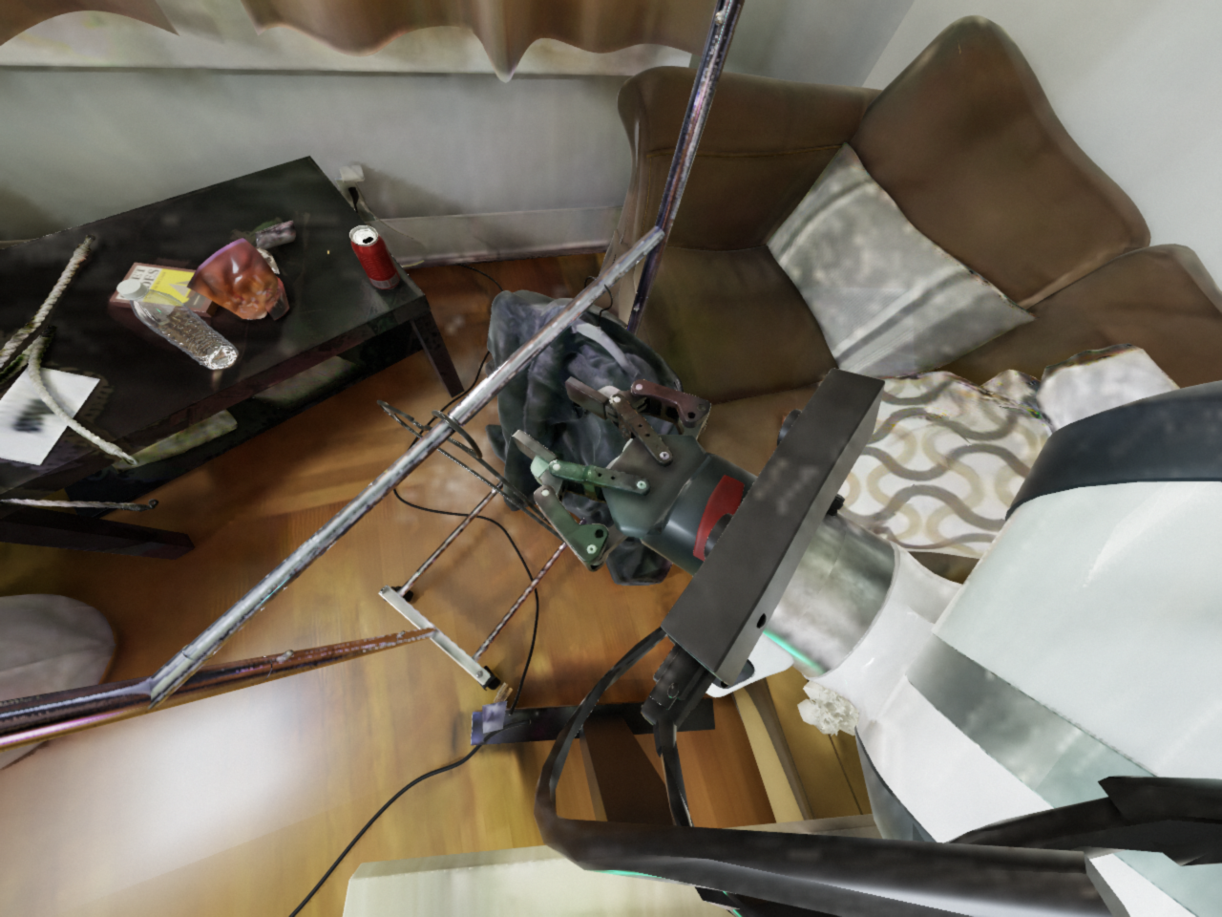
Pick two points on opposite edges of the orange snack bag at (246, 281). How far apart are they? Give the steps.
Real size ≈ 13.4 cm
Edges: (230, 311), (261, 255)
Size in pixels = √((261 − 230)² + (311 − 255)²) = 64 px
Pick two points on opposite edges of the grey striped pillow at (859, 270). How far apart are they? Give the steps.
Real size ≈ 58.8 cm
Edges: (794, 211), (957, 359)
Size in pixels = √((957 − 794)² + (359 − 211)²) = 220 px
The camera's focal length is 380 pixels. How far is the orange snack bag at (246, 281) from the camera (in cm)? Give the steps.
Distance from the camera = focal length × real size / size in pixels = 380 × 13.4 / 64 = 79.6 cm
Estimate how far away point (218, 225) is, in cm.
90.5
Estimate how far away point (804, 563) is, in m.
0.184
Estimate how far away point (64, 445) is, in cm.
69.2
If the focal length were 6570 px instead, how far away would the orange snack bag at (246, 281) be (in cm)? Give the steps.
Distance from the camera = focal length × real size / size in pixels = 6570 × 13.4 / 64 = 1375.6 cm
